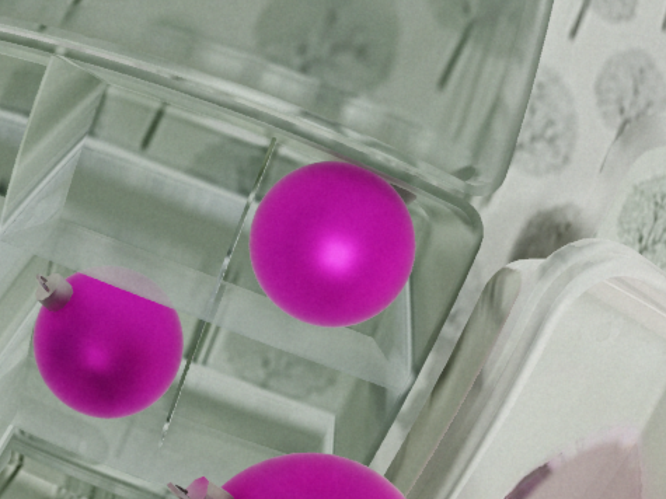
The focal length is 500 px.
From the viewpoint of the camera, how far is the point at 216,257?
0.191 metres

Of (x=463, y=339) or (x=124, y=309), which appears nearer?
(x=124, y=309)

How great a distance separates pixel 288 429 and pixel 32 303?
0.405 ft

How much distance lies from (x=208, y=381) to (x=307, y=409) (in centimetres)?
4.5

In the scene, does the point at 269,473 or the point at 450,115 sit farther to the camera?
the point at 450,115

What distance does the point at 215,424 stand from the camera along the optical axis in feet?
0.664

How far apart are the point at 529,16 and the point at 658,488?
0.230 metres

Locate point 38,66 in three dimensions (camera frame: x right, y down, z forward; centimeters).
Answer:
(-11.6, -7.8, 16.8)

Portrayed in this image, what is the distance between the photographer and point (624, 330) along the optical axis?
0.715 ft

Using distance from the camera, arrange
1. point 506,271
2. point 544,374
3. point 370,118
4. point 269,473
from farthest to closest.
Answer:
point 544,374
point 506,271
point 370,118
point 269,473

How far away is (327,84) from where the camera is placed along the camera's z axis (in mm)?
158

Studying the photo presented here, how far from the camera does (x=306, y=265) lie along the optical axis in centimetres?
14.1

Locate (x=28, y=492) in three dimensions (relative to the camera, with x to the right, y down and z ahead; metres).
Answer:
(-0.142, 0.112, 0.181)

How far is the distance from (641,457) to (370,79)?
233 mm

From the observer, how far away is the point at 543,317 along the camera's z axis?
0.134 metres

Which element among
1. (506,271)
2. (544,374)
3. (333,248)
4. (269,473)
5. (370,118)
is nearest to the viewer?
(269,473)

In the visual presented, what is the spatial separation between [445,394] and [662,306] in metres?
0.093

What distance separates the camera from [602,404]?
22.4 cm

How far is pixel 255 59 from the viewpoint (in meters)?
0.154

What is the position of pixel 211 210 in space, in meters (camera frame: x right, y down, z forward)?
(-0.047, -0.015, 0.188)

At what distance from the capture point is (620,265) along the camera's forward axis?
134 mm

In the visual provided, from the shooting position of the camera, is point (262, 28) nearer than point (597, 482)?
Yes

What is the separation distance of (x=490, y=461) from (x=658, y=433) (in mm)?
99
